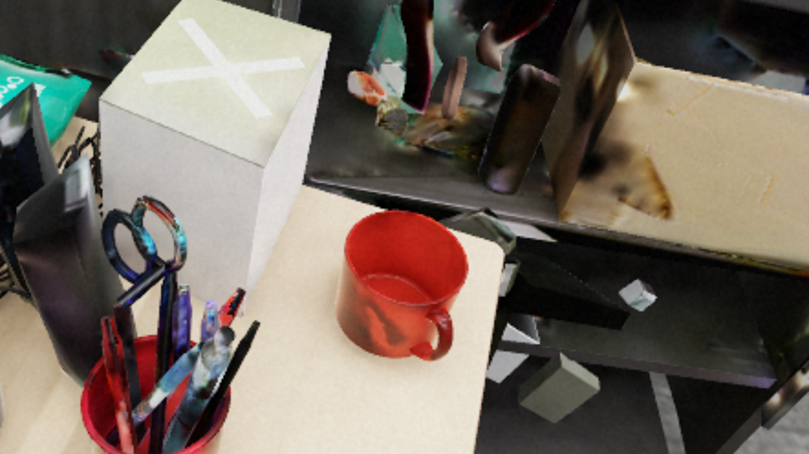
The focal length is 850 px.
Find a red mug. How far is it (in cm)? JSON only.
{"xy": [392, 259], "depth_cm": 67.7}
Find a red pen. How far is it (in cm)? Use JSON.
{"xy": [116, 379], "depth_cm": 49.7}
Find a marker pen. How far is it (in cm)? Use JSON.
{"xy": [185, 412], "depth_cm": 49.5}
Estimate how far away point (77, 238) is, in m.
0.461
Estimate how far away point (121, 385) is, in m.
0.499
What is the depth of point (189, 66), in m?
0.583
